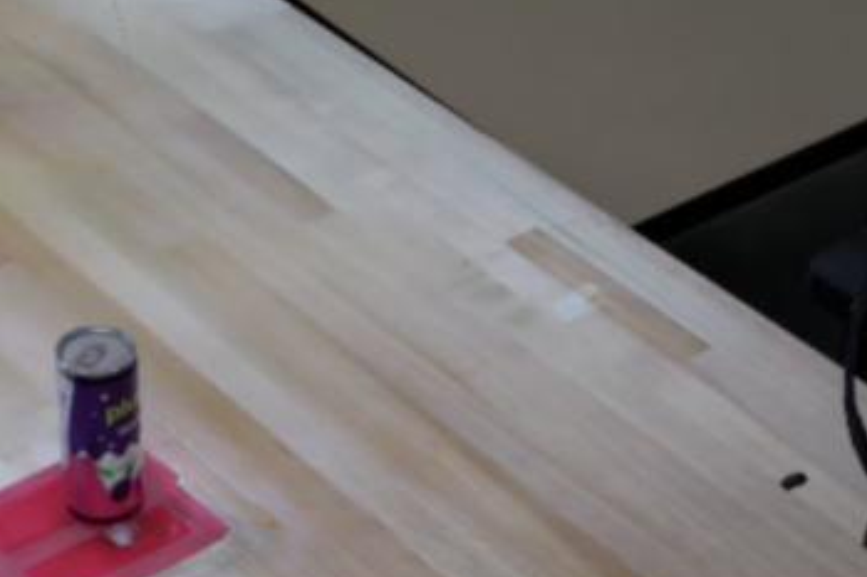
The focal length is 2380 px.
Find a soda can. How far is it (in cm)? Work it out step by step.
Location: (115, 446)
Endpoints: (93, 324), (106, 532)
Apparent span = √((106 − 93)² + (532 − 324)²) = 208 px
True span ≈ 14.0 cm
Depth = focal length × true span / apparent span = 2380 × 14.0 / 208 = 160.2 cm
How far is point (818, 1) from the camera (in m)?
2.065
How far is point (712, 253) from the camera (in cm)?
301.7
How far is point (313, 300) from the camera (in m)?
1.751
